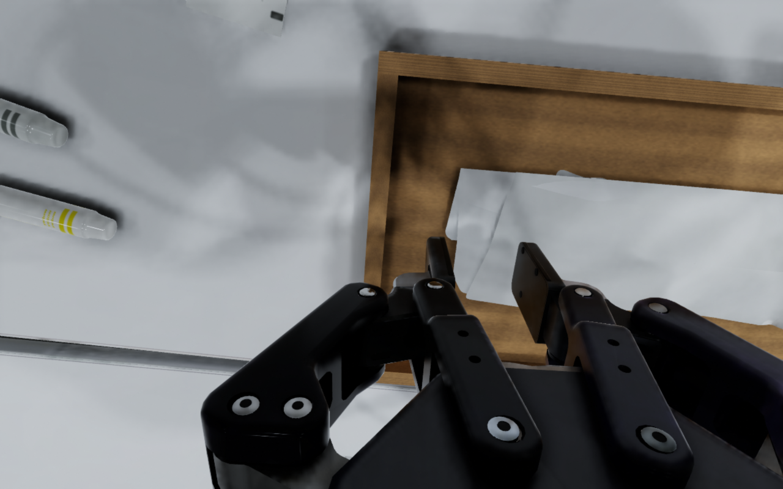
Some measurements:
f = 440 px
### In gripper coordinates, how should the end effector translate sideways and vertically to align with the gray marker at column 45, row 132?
It's 0.187 m left and 0.042 m up in the gripper's frame.

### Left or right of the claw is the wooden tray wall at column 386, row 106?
That's left.

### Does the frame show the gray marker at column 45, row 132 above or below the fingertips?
The gray marker at column 45, row 132 appears above the fingertips in the frame.

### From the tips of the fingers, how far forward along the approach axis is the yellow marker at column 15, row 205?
About 0.035 m.

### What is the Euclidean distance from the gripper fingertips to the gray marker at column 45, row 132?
It measures 0.195 m.

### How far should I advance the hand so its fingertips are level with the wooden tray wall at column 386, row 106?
0.026 m forward.

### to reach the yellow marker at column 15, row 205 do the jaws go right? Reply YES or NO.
NO.

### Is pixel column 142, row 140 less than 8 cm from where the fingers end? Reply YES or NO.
NO.

